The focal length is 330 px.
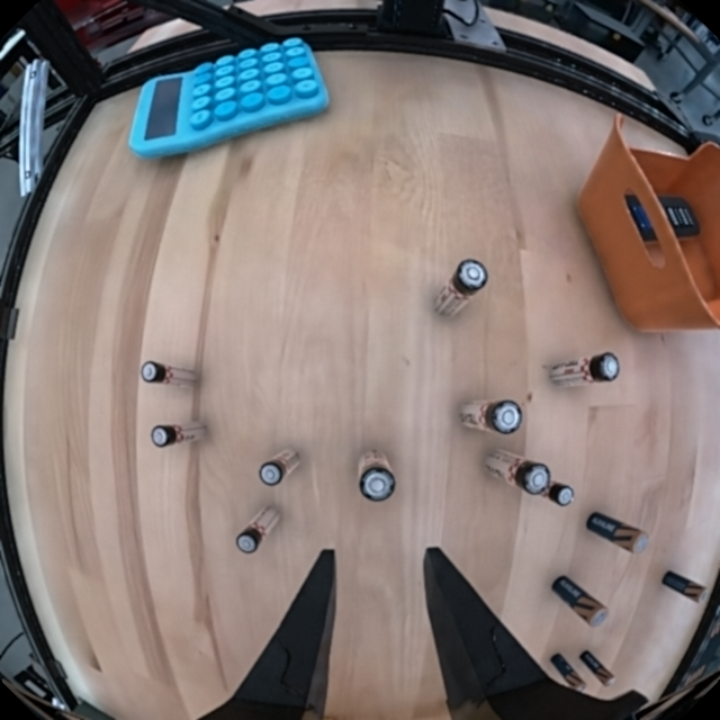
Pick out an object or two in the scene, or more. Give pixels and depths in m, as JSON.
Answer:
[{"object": "copper top battery", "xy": [591, 617], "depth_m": 0.111}, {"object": "blue calculator", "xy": [215, 117], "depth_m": 0.183}]

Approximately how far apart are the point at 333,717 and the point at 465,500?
0.207m

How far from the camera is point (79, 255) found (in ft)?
0.613

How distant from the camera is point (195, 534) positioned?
164 mm

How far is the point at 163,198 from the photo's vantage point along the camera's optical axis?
0.191 metres

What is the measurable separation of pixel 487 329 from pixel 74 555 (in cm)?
34.2

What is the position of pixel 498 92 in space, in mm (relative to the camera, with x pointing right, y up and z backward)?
(121, 234, -206)

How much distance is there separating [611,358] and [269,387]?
0.177 m

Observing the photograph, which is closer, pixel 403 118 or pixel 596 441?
pixel 596 441

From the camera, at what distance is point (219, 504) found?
0.167 metres

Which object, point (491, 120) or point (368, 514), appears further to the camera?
point (491, 120)

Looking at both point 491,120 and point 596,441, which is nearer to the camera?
point 596,441

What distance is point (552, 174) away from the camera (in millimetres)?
194

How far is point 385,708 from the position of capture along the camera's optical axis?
145 mm

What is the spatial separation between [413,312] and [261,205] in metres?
0.117

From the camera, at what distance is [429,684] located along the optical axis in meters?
0.149

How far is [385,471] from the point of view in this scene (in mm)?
122

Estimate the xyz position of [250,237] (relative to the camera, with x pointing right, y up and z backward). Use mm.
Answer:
(-67, 75, -186)
